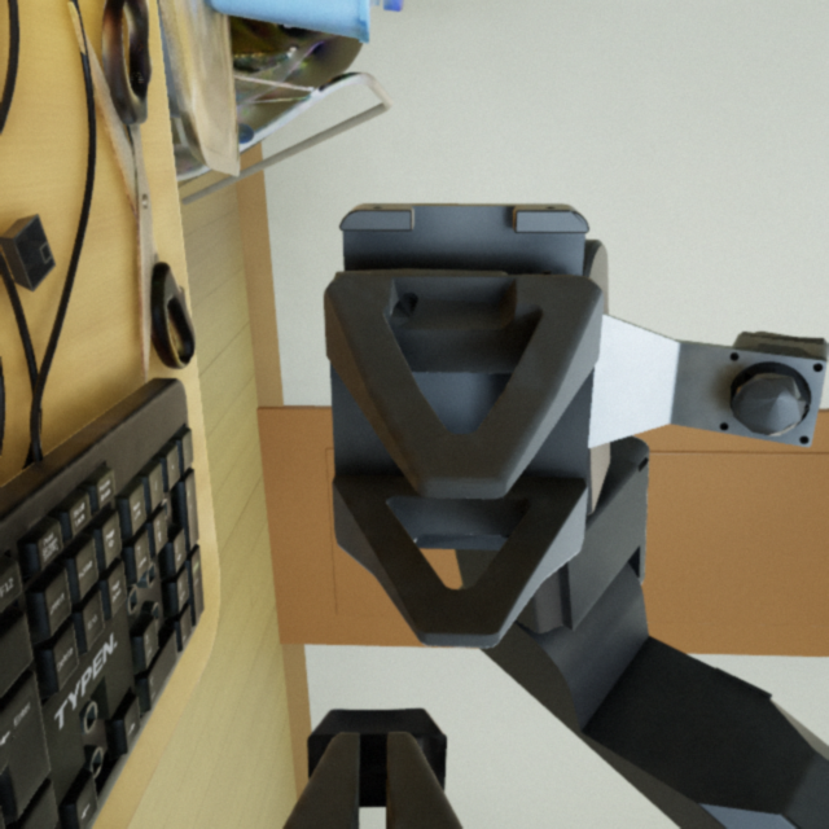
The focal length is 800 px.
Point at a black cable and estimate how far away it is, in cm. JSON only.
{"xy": [36, 378], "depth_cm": 25.4}
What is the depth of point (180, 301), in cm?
36.5
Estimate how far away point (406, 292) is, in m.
0.194
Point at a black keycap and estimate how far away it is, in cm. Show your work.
Position in the image: (31, 268)
Edges: (16, 220), (38, 285)
Apparent span = √((38 - 16)² + (285 - 220)²) = 69 px
Physical span ≈ 2.0 cm
Depth = focal length × physical span / apparent span = 800 × 2.0 / 69 = 23.2 cm
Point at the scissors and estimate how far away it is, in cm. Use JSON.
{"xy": [158, 299], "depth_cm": 34.2}
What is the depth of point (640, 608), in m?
0.523
